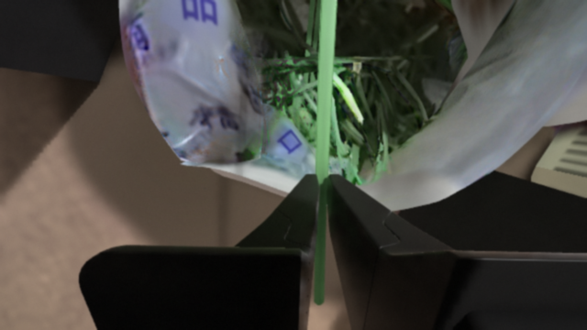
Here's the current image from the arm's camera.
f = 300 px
Estimate the camera's range to the green leaf @ column 307, row 39. Answer in m. Tell me briefly.
Estimated at 0.343m.

Which would the camera see as farther away: pixel column 538, row 162 or pixel column 207, row 65? Tell me briefly.
Looks like pixel column 538, row 162.

Find the distance between the green leaf @ column 307, row 39 and pixel column 257, row 11. Answer in m. Tell me briefly.
Estimated: 0.083m.

If I'm looking through this camera, how far away is pixel column 570, row 212? Answer in m. Tell me briefly.
I'd estimate 0.214m.

What's the depth of pixel column 459, row 162 in this frame? Answer in m. Tell me briefly.
About 0.243m.

depth from camera for pixel column 257, row 11
Answer in m. Tell me briefly.
It's 0.372m away.

